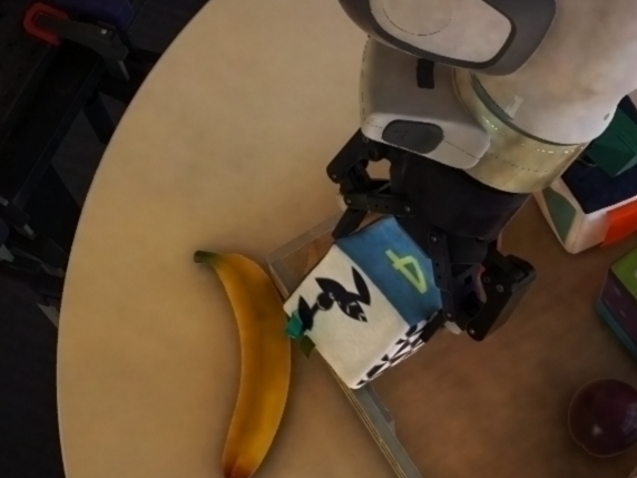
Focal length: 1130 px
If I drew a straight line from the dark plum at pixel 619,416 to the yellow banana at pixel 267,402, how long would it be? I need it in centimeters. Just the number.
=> 24.4
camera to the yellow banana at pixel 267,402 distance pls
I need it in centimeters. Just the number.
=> 81.2
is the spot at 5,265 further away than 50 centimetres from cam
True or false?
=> True.
